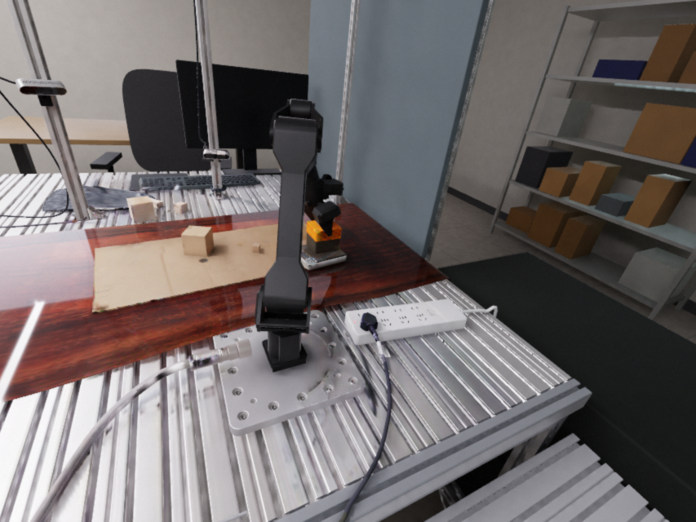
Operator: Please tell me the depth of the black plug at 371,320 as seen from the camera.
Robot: 66.9cm
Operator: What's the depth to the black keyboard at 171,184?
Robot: 130.5cm
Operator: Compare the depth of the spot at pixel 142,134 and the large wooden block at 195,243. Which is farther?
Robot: The spot at pixel 142,134
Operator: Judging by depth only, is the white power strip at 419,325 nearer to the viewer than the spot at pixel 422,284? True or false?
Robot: True
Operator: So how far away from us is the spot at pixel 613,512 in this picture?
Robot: 53.7cm
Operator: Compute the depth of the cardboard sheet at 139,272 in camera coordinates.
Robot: 80.2cm
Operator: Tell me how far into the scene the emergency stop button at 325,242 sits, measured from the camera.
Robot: 92.1cm
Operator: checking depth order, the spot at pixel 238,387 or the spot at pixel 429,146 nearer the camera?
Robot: The spot at pixel 238,387
